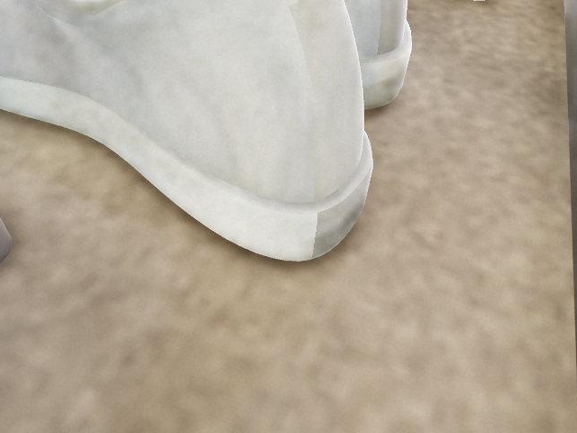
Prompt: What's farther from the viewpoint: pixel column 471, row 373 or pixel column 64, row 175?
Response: Pixel column 64, row 175.

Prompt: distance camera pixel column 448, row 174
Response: Around 8.8 inches.

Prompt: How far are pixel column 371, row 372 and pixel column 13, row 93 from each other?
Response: Around 7.1 inches.

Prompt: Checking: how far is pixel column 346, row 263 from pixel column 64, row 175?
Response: Around 4.6 inches.

